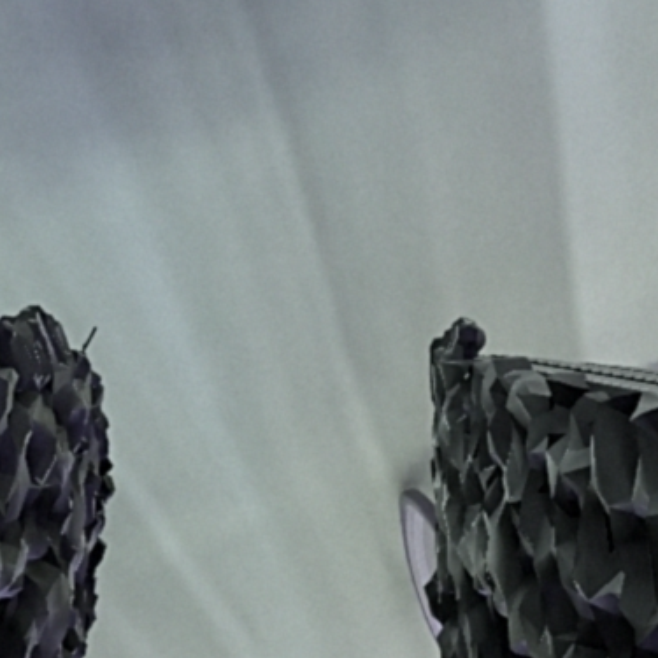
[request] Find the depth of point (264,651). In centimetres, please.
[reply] about 23.9cm
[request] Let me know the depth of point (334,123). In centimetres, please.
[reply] about 16.0cm
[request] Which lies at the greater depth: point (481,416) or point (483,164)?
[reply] point (483,164)
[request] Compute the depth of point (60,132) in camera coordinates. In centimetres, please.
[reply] about 15.0cm
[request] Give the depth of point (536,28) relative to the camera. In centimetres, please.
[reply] about 15.9cm
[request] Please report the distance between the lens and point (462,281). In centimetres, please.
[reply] about 18.7cm
